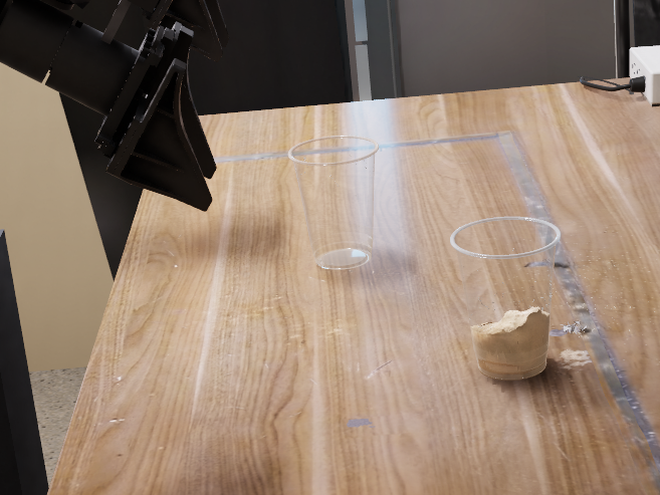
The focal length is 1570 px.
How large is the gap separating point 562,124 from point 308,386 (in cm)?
78.1

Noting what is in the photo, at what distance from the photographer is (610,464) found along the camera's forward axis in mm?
1223

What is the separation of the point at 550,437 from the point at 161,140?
1.290 ft

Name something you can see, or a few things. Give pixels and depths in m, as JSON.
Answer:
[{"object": "clear container", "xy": [339, 158], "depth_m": 1.674}]

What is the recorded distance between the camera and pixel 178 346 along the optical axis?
1.50 metres

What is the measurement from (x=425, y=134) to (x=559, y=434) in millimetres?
845

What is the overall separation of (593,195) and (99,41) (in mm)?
762

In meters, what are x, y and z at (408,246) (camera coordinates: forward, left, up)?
(1.691, -0.084, 0.001)

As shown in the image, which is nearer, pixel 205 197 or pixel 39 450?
pixel 205 197

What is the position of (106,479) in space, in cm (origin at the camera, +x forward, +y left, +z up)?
(126.9, 18.1, -18.8)

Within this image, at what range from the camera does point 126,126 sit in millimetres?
1214

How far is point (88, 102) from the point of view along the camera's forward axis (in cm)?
121.0

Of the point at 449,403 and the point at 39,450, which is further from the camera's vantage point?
the point at 39,450

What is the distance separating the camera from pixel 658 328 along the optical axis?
144.3 cm

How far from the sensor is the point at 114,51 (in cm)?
120.1

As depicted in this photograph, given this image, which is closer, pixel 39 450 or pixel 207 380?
pixel 207 380

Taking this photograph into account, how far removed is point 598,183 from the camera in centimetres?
182.4

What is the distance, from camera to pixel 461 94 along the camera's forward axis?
2219 millimetres
